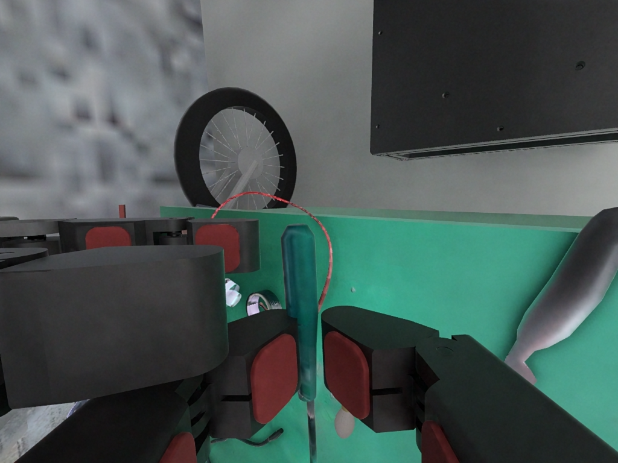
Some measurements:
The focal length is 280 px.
How far does the silver steel knife at (577, 276) sit from the red cable at (328, 279)?
=> 0.176 metres.
What's the camera's distance to the red cable at (328, 279)?
=> 0.272 metres.
Could you estimate how far the teal handled screwdriver at (299, 273) is from the camera?
=> 0.144 metres.
How far from the camera would you say the silver steel knife at (577, 276) is?
=> 0.161 metres.
